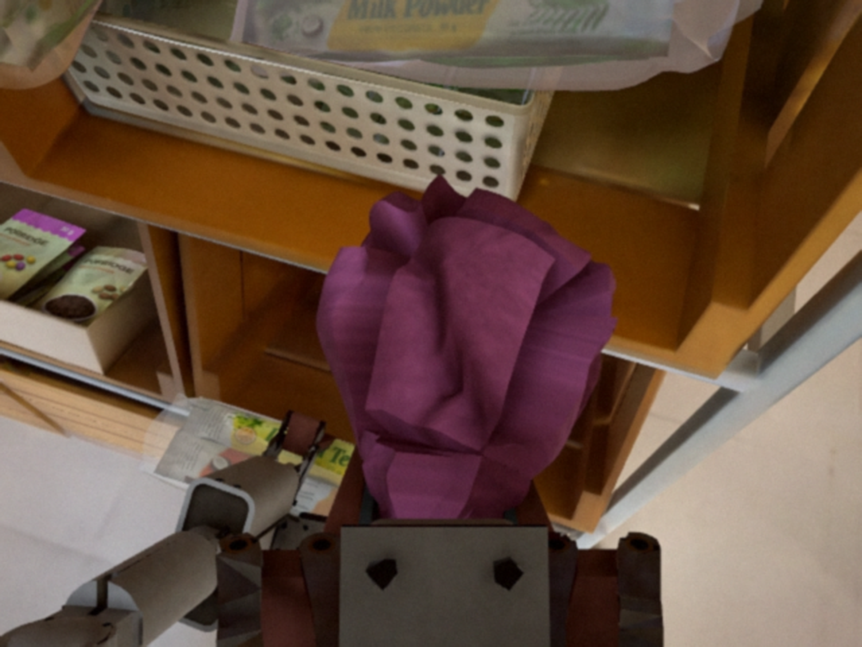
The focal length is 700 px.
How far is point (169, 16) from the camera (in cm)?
45.9
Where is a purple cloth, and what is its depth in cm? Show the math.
Position in the image: (480, 312)
Endpoints: (375, 500), (522, 206)
Size in the image = √((522 - 375)² + (500 - 206)²) = 329 px
True size ≈ 8.8 cm
Depth = focal length × true size / size in the image = 700 × 8.8 / 329 = 18.7 cm
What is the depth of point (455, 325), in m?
0.173
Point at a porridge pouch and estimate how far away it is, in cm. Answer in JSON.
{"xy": [34, 279], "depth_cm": 93.2}
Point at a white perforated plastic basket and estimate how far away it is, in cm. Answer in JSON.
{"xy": [197, 111], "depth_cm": 43.6}
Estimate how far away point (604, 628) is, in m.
0.155
